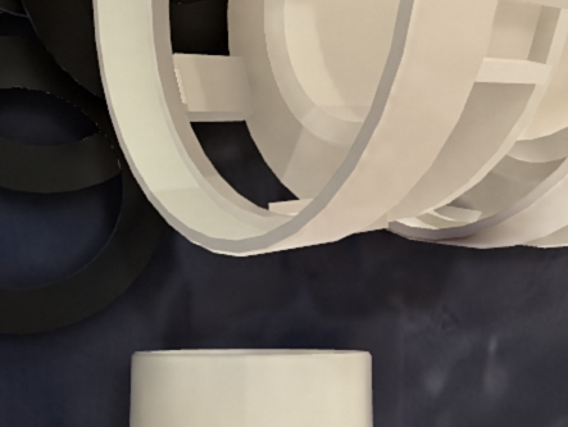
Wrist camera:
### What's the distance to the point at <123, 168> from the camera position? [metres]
About 0.154 metres.

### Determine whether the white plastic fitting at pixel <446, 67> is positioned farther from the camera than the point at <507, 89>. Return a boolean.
False

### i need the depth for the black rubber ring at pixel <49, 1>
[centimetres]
About 13.0 centimetres.

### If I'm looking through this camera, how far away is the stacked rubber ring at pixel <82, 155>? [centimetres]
About 15.3 centimetres.

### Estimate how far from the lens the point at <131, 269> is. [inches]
About 6.2 inches.

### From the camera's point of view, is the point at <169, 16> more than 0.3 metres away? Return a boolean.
False

